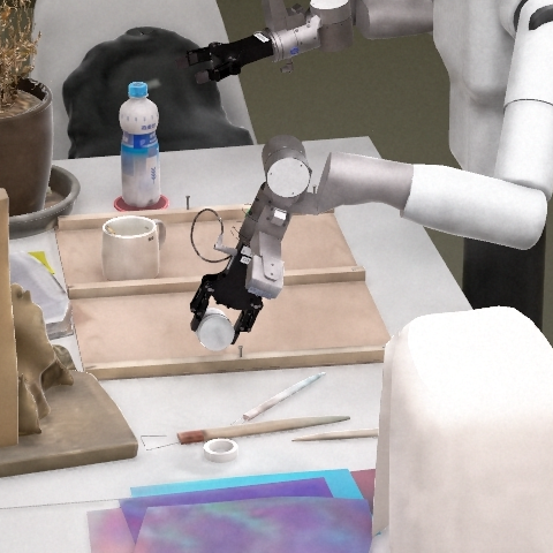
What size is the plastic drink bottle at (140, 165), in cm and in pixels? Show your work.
Actual span ≈ 18.5 cm
Opposite edges: (139, 96), (141, 207)
Span in pixels = √((141 - 139)² + (207 - 96)²) = 111 px
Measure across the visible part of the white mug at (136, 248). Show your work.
Actual span ≈ 9.2 cm
Opposite edges: (101, 248), (161, 248)
Span in pixels = 161 - 101 = 60 px
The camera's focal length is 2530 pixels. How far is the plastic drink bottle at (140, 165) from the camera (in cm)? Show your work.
Distance = focal length × actual span / span in pixels = 2530 × 18.5 / 111 = 421.7 cm
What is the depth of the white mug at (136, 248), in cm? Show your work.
Distance = focal length × actual span / span in pixels = 2530 × 9.2 / 60 = 387.9 cm
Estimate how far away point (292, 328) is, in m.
3.720
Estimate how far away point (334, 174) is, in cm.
341.0
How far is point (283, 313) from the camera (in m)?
3.767
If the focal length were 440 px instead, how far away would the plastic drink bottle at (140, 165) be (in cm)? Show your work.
Distance = focal length × actual span / span in pixels = 440 × 18.5 / 111 = 73.3 cm
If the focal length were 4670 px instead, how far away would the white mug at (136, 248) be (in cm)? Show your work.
Distance = focal length × actual span / span in pixels = 4670 × 9.2 / 60 = 716.1 cm
